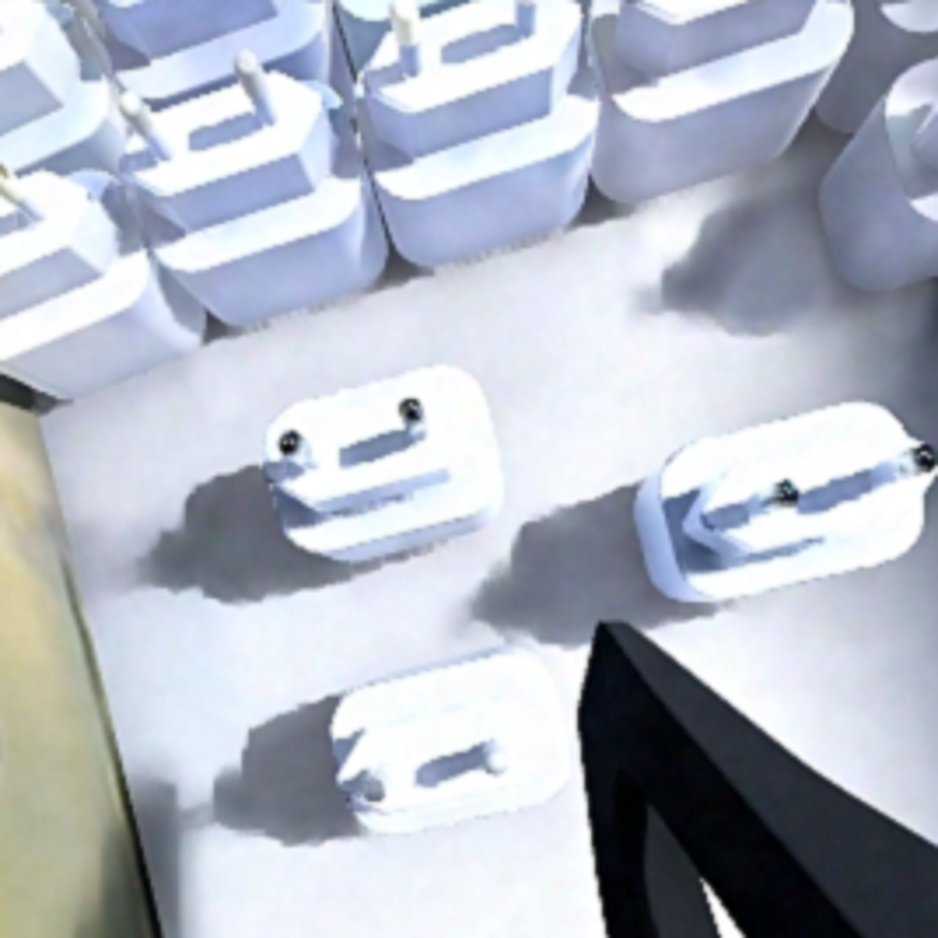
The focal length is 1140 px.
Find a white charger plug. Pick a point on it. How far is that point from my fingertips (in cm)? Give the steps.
Where the fingertips would meet: at (286, 679), depth ~ 11.8 cm
White charger plug: at (393, 456), depth ~ 18.3 cm
Ahead = object depth - fingertip depth = 18.3 - 11.8 = 6.5 cm
Right of the fingertips ~ 1.5 cm
Down from the fingertips ~ -3.3 cm
Total distance = sqrt(ahead**2 + right**2 + down**2) = sqrt(6.5**2 + 1.5**2 + (-3.3)**2) = 7.4 cm
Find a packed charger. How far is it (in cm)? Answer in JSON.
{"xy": [225, 197], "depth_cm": 19.5}
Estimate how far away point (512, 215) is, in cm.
22.0
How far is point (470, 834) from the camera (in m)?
0.242
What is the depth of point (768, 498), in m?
0.158
